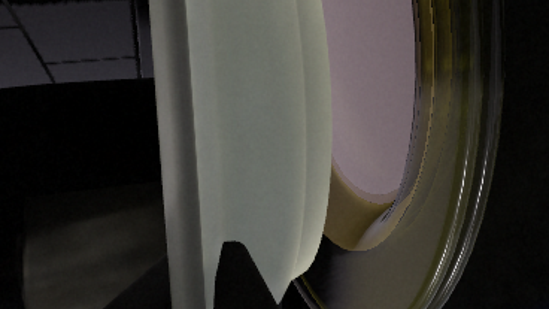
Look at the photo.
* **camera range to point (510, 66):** 6 in
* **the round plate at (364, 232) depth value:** 8 in
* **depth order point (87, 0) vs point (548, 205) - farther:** point (87, 0)
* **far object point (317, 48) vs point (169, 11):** point (317, 48)
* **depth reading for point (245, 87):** 3 in
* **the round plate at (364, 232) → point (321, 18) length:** 4 in
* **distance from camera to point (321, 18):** 4 in
